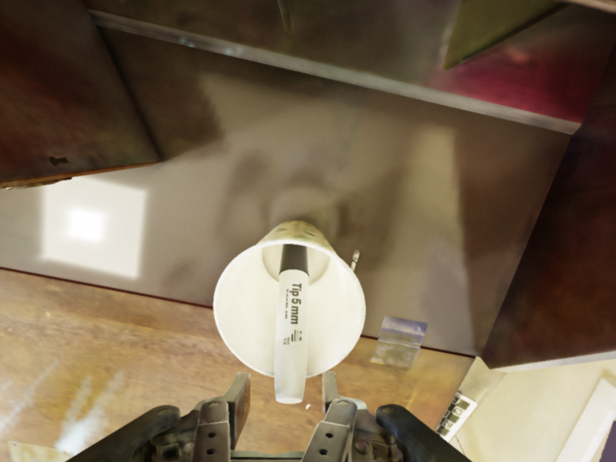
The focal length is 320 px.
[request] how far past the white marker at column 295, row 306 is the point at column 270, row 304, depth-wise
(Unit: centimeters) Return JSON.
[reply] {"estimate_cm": 4.2}
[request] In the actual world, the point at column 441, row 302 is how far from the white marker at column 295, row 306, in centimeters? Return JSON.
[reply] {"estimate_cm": 16.4}
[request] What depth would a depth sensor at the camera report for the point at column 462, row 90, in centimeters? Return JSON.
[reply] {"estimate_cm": 24.6}
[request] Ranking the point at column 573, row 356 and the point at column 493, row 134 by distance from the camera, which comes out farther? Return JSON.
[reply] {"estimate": "point at column 493, row 134"}
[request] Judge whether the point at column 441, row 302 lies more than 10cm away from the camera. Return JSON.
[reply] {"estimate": true}
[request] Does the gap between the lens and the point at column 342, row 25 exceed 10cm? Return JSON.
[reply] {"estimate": true}
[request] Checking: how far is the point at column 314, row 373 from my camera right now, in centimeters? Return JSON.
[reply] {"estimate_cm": 19.3}
